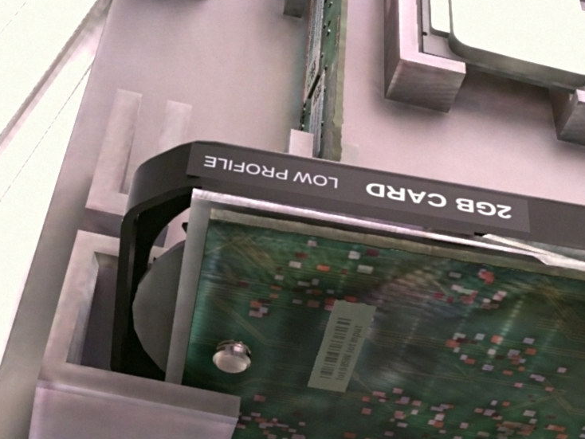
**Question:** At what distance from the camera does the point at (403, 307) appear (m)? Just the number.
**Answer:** 0.149

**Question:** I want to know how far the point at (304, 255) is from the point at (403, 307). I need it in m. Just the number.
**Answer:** 0.017

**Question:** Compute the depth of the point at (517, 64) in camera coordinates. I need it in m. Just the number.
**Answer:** 0.289

